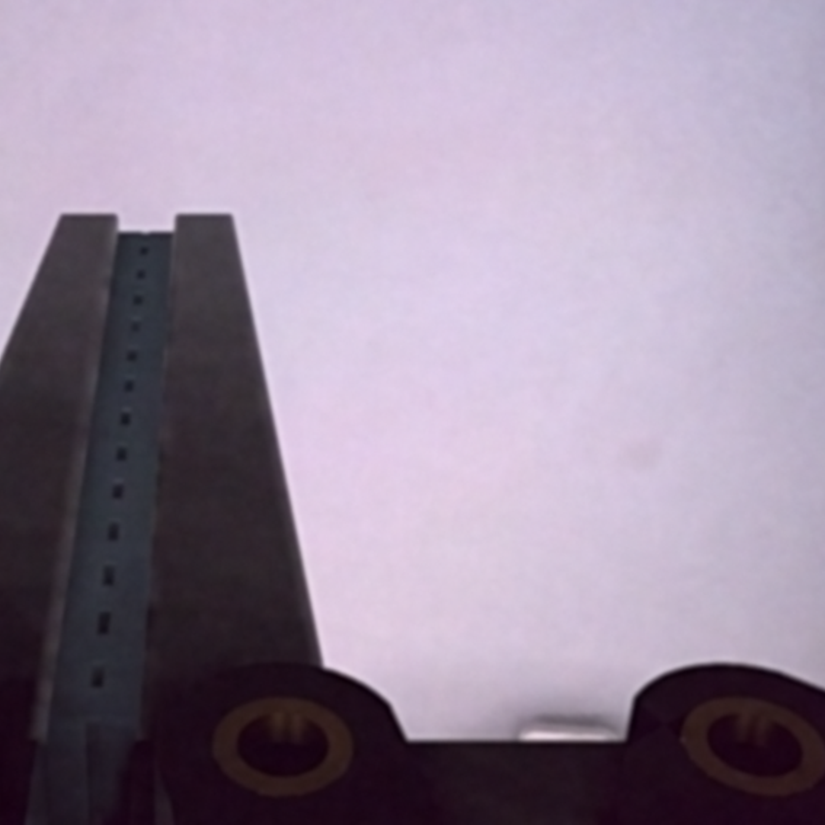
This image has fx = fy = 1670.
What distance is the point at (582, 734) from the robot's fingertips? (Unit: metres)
I'd put it at 0.238 metres.
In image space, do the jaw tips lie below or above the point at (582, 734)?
The jaw tips appear above the point at (582, 734) in the frame.
